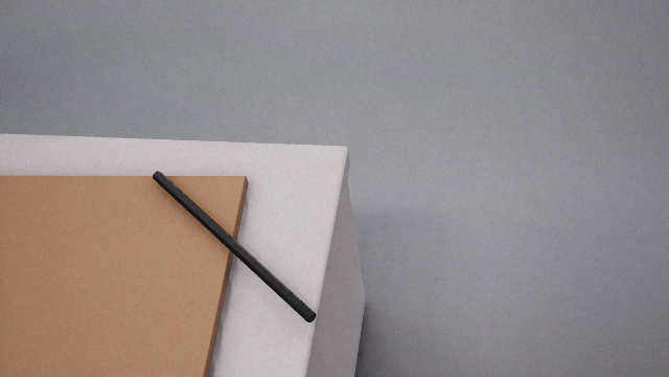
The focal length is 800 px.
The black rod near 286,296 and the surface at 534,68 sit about 87 cm from each other.
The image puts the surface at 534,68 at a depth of 147 cm.
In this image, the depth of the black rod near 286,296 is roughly 79 cm.
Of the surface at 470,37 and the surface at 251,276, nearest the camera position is the surface at 251,276.
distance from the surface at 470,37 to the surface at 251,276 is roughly 87 cm
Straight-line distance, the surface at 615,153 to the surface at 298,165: 68 cm.
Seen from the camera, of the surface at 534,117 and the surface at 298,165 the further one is the surface at 534,117.
